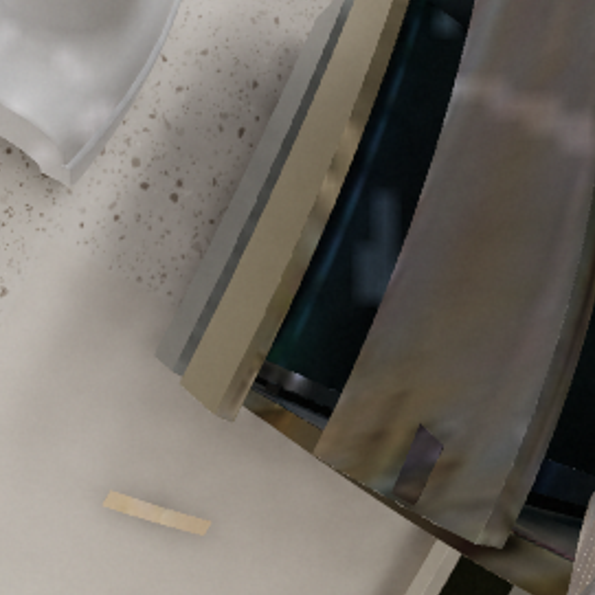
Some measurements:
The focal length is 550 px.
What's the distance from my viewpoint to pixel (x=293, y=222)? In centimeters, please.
50.4 centimeters
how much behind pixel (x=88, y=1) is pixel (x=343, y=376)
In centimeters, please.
19.8 centimeters
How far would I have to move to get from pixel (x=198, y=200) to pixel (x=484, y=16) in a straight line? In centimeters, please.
62.2 centimeters
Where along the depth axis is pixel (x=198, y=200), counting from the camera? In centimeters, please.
89.9 centimeters
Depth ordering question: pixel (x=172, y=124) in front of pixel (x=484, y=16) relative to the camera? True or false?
false
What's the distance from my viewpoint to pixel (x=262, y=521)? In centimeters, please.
97.6 centimeters
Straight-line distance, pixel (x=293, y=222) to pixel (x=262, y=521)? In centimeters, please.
67.8 centimeters
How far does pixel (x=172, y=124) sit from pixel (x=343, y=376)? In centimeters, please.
52.1 centimeters
